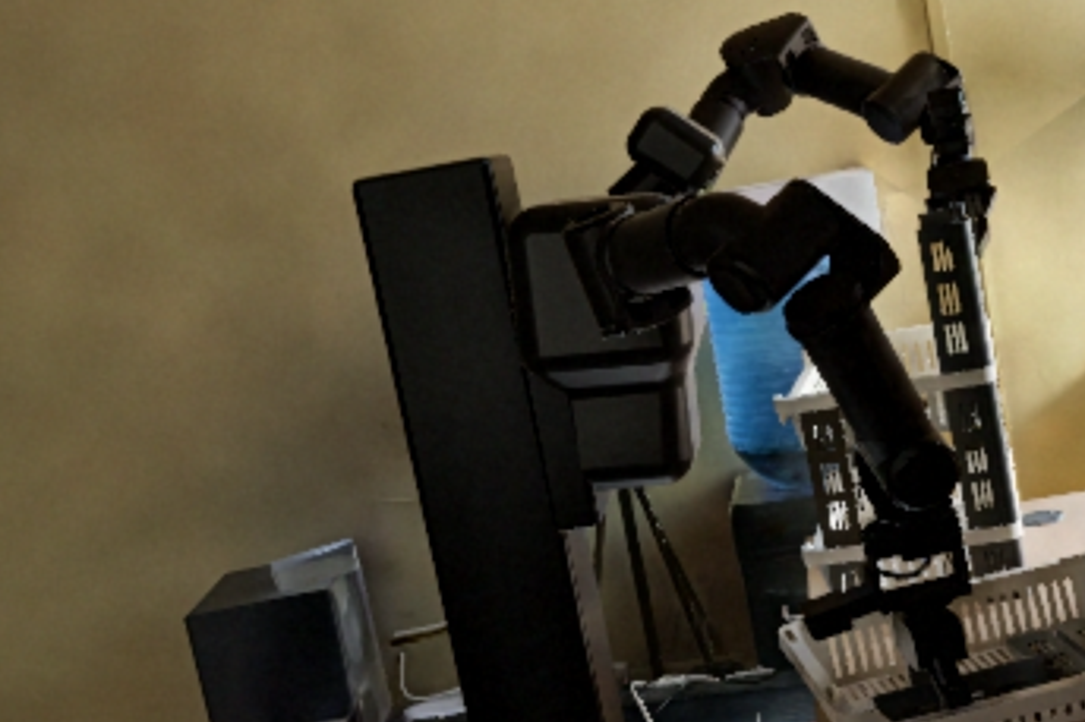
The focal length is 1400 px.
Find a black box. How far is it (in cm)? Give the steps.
Pixel: (269, 714)
Endpoints: (202, 690), (378, 650)
Apparent size = √((378 - 202)² + (690 - 650)²) = 180 px
Physical size ≈ 33.5 cm
Distance from the camera = focal length × physical size / apparent size = 1400 × 33.5 / 180 = 260.6 cm
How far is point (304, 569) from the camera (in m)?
2.549
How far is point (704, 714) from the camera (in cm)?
237.5
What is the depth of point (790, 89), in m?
2.109
